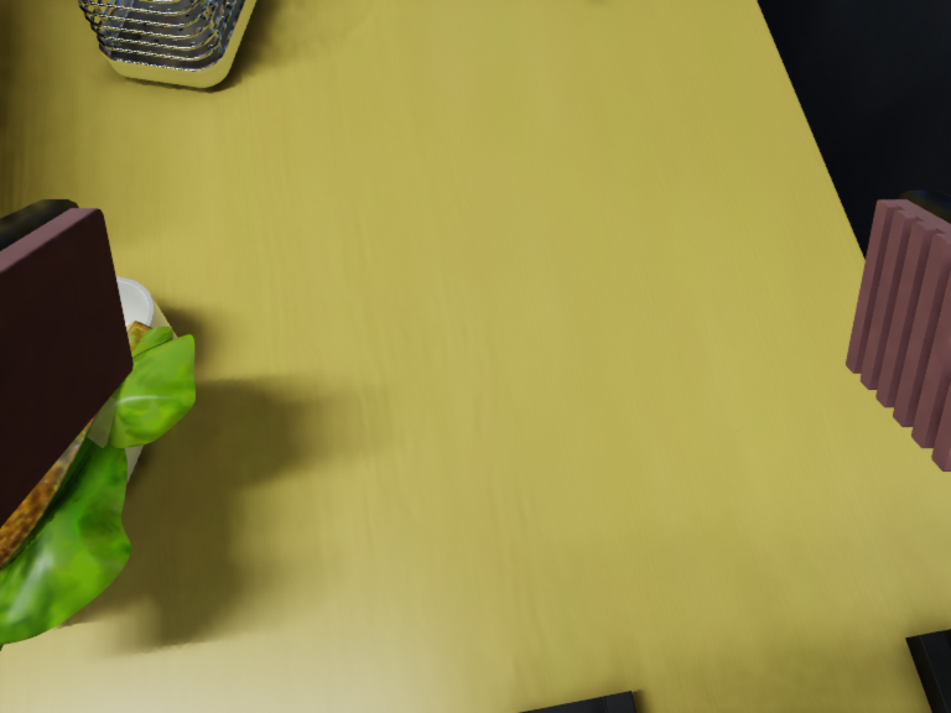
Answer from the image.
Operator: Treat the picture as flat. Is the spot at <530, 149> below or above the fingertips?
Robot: above
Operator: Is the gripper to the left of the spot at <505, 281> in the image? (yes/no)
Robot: yes
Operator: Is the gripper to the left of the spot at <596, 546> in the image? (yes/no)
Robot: yes
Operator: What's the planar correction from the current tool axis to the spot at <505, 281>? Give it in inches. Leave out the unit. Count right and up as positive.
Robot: 0.6, -4.8
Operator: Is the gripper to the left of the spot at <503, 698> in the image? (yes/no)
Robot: yes
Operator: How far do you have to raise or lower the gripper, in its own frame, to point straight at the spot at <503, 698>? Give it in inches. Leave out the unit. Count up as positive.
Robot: -10.1
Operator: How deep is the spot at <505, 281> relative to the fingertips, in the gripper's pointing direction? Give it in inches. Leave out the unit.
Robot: 12.5
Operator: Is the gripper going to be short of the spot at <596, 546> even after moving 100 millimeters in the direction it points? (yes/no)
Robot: yes
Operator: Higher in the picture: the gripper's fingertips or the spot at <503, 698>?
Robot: the gripper's fingertips
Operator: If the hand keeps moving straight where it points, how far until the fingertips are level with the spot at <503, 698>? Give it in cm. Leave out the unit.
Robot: 16.5
